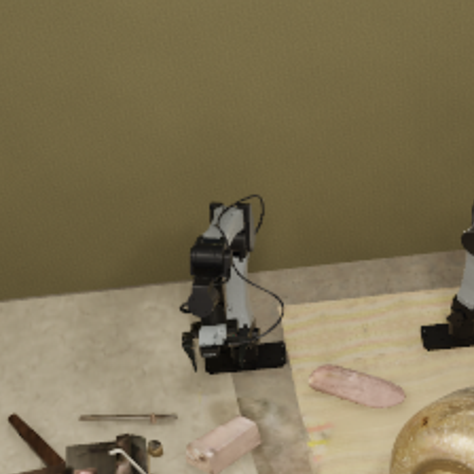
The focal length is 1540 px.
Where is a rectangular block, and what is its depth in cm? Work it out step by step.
Pixel: (229, 449)
Edge pixels: (191, 465), (256, 427)
Apparent size = √((256 - 191)² + (465 - 427)²) = 75 px
Physical size ≈ 17.5 cm
Depth = focal length · physical size / apparent size = 1540 · 17.5 / 75 = 359.3 cm
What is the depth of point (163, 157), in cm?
364.4
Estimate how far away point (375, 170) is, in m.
3.711
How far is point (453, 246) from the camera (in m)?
3.922
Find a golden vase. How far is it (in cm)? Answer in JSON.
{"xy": [460, 443], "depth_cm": 313.1}
